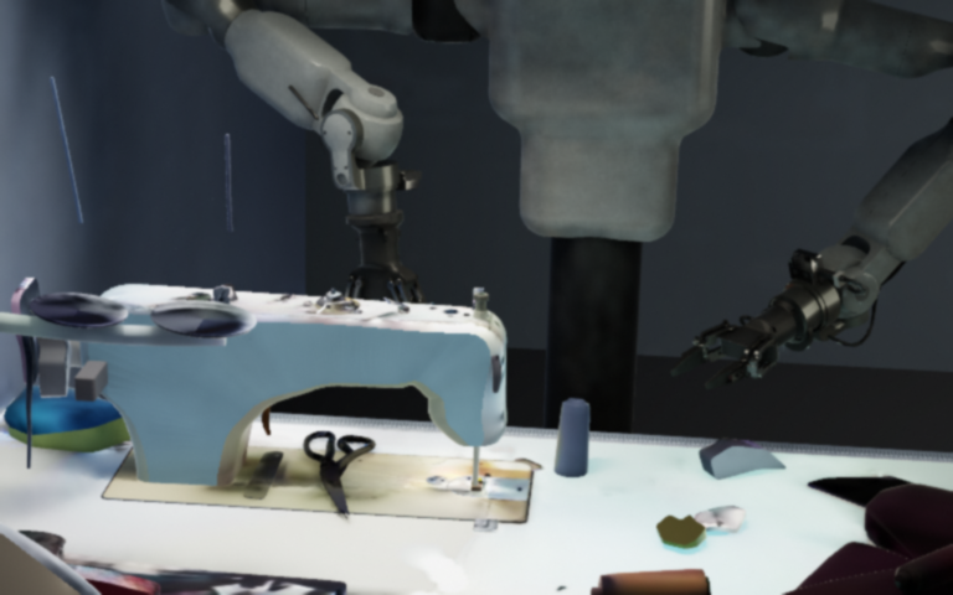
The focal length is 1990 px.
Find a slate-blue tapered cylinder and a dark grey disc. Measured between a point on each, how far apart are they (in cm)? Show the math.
Slate-blue tapered cylinder: pixel (570, 427), depth ≈ 252.2 cm
Dark grey disc: pixel (82, 314), depth ≈ 216.2 cm
Offset in the image plane ≈ 56.6 cm
Depth offset = 252.2 - 216.2 = 36.0 cm
Distance = sqrt(offset in the image plane^2 + depth offset^2) = sqrt(56.6^2 + 36.0^2) = 67.1 cm
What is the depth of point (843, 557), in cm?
228.4
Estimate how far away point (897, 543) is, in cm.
230.7
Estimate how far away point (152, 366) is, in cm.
242.5
